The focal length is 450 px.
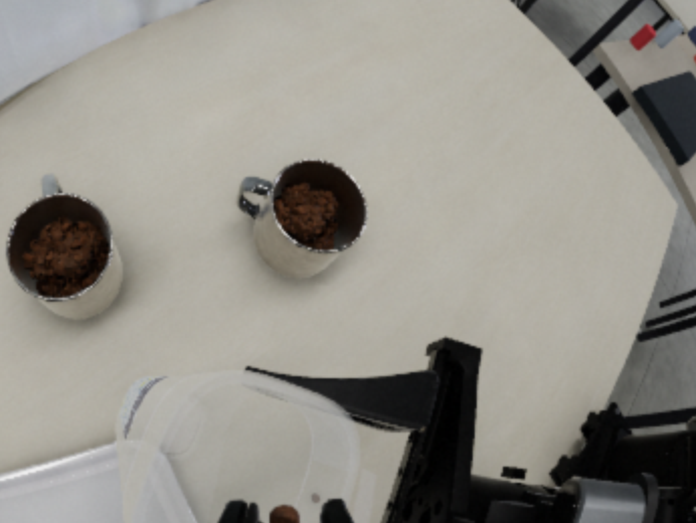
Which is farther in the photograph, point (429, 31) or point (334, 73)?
point (429, 31)

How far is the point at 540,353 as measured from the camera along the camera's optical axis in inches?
19.29

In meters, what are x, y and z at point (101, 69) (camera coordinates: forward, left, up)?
(0.394, 0.257, 0.200)

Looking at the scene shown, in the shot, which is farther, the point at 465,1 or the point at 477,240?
the point at 465,1

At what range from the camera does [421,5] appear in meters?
0.612

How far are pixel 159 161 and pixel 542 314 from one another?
1.487ft

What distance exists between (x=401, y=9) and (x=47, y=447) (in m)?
0.686

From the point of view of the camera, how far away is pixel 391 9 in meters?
0.582

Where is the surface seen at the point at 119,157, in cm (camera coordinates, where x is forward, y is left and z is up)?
(37.8, 21.4, 9.5)

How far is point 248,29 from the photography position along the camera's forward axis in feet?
1.567

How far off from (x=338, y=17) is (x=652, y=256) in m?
0.619

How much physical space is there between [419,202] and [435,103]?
0.151 m

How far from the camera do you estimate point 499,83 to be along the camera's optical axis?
0.614 metres

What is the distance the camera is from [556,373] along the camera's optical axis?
491mm

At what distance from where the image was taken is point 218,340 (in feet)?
1.206

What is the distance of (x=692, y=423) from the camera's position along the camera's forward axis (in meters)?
0.330

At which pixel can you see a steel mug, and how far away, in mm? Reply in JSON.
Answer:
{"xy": [306, 264], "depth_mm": 370}

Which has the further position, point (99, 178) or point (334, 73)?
point (334, 73)
